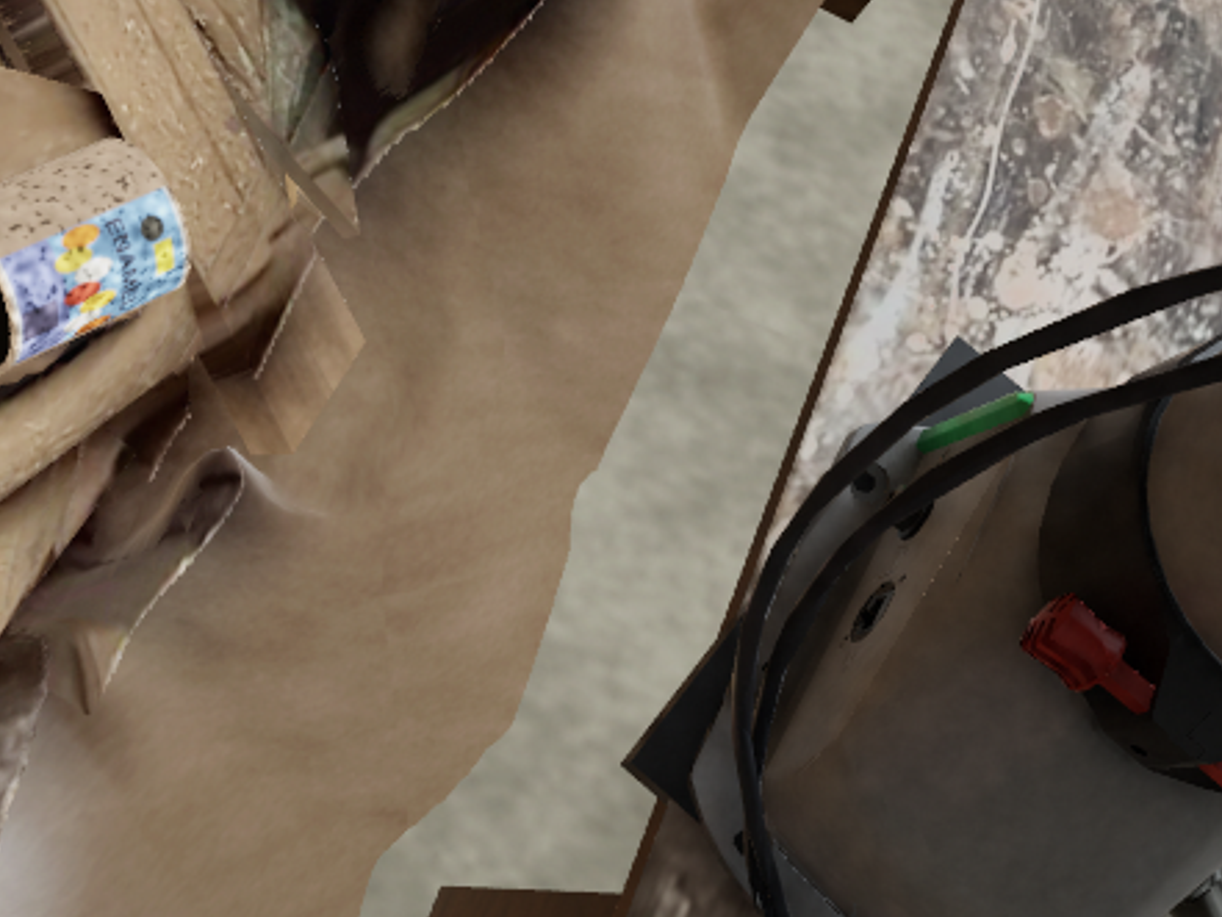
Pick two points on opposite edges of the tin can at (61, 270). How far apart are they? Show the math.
True size: about 10.2 cm
Endpoints: (17, 174), (89, 332)
Size in pixels = sqrt((89 - 17)^2 + (332 - 174)^2) = 174 px
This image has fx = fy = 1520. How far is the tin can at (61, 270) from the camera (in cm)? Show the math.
Depth = focal length * true size / size in pixels = 1520 * 10.2 / 174 = 89.1 cm
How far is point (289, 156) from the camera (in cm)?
103.6
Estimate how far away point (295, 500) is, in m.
1.06
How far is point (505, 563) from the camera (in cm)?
117.2
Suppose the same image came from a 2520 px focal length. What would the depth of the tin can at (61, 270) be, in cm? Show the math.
Depth = focal length * true size / size in pixels = 2520 * 10.2 / 174 = 147.7 cm
